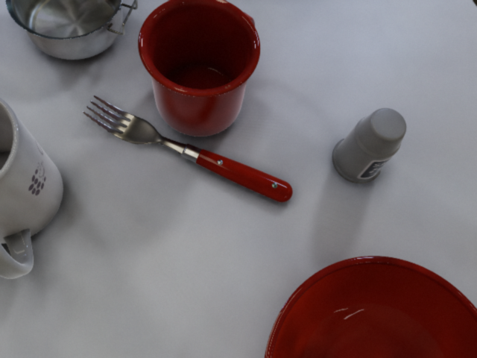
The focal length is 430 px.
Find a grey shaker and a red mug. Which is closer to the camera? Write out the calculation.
Grey shaker: at (367, 148), depth ~ 33.4 cm
Red mug: at (215, 68), depth ~ 40.7 cm
Comparison: 33.4 < 40.7
Closer: grey shaker
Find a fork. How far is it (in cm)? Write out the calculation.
Location: (203, 157)
Edge pixels: (88, 108), (289, 199)
Apparent size = sqrt((289 - 88)**2 + (199 - 108)**2) = 221 px
Physical size ~ 19.1 cm
Depth = focal length * physical size / apparent size = 430 * 19.1 / 221 = 37.2 cm
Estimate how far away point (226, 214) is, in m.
0.36
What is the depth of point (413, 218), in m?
0.38
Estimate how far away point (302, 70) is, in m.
0.42
